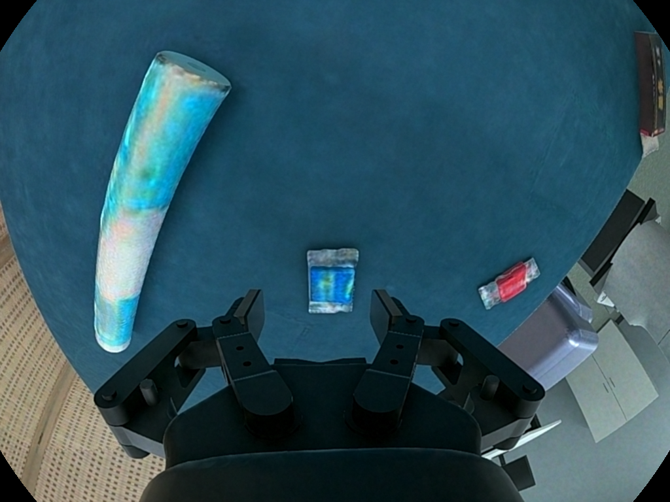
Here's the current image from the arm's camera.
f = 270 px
From where this photo was taken, how far away is the blue wrapped candy @ column 333, row 277? 20.7 cm
Quick check: how far is the blue wrapped candy @ column 333, row 277 from the spot at pixel column 620, row 268? 40.4 cm
How much more distant from the viewpoint is the red wrapped candy @ column 500, row 286 than the spot at pixel column 456, row 378? 13.4 cm
How far is it from the red wrapped candy @ column 500, row 286 over to the spot at pixel column 371, row 299? 16.3 cm
In this picture, how far from the camera is the spot at pixel column 371, row 299? 15.2 cm
Which is closer: the spot at pixel column 121, row 180, the spot at pixel column 91, row 403? the spot at pixel column 121, row 180
How far does the spot at pixel column 403, row 374 lie from the point of view of this shot? 6.8 cm
